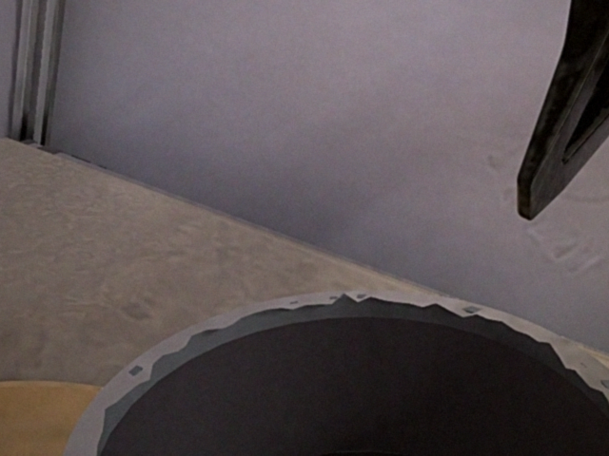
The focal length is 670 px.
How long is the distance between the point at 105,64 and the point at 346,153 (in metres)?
0.263

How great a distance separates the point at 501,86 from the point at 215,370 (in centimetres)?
54.6

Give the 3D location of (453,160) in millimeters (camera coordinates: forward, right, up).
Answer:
(594, 132, 60)

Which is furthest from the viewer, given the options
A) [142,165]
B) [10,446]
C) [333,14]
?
[142,165]

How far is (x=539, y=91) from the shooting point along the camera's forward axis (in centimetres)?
55.5

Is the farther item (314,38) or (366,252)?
(366,252)

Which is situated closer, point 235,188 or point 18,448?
point 18,448

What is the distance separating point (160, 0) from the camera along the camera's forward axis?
63.4cm

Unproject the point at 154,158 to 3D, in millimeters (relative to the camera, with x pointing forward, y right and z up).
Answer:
(688, -154, 72)

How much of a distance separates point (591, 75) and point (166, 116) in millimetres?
567

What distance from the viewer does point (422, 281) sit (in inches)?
25.15

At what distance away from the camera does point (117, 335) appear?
1.276 feet

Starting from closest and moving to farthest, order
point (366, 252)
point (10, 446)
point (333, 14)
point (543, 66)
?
1. point (10, 446)
2. point (543, 66)
3. point (333, 14)
4. point (366, 252)

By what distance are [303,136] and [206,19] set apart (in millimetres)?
141

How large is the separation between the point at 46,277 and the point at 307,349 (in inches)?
15.60

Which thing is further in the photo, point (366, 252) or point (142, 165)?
point (142, 165)

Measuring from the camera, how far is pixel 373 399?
69 millimetres

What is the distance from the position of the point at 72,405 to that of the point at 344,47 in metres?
0.403

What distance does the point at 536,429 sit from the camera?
0.193 ft

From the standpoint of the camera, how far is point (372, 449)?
0.233 ft

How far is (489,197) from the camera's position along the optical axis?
1.951ft

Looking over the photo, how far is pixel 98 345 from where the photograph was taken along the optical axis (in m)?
0.377

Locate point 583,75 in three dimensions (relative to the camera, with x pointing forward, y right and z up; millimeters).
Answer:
(143, 59, 32)
